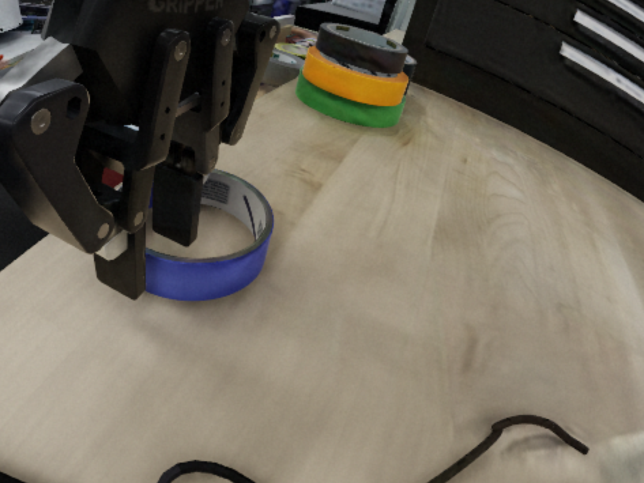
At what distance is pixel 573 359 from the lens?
0.240 m

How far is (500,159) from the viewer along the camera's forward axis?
469 millimetres

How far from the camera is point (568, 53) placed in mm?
501

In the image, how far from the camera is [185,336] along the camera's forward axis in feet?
0.596

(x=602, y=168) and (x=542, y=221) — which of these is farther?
(x=602, y=168)

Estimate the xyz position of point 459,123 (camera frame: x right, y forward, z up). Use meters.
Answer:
(0.175, 0.528, 0.150)

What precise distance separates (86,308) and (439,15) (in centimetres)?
57.2

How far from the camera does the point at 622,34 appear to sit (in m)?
0.462

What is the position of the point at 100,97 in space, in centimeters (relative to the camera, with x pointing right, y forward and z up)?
(-5.9, 10.5, 4.0)

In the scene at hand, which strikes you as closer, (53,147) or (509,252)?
(53,147)

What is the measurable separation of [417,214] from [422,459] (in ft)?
0.618

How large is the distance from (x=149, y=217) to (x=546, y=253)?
300 millimetres

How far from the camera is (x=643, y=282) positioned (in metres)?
0.359

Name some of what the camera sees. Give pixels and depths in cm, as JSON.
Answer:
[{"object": "black tape roll", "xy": [342, 44], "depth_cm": 39.4}, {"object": "green tape roll", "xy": [379, 114], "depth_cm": 41.6}, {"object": "blue tape roll", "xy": [236, 193], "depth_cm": 24.6}]

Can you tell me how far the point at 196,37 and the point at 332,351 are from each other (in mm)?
144

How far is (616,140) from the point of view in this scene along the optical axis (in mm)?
555

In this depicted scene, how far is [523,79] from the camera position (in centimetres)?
55.2

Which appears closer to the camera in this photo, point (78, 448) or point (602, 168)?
point (78, 448)
